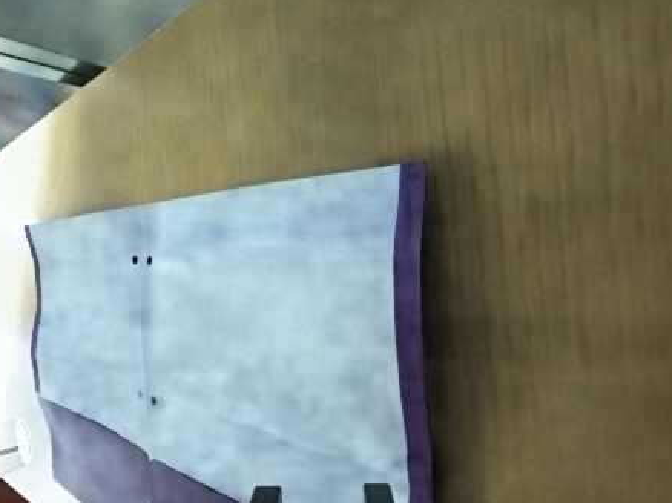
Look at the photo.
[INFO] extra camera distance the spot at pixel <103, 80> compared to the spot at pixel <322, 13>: 14 cm
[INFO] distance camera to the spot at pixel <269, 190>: 23 cm
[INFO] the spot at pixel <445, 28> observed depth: 17 cm
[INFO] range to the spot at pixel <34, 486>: 51 cm
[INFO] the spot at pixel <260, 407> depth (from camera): 25 cm
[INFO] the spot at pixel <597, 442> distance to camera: 14 cm
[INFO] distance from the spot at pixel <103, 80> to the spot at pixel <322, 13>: 23 cm
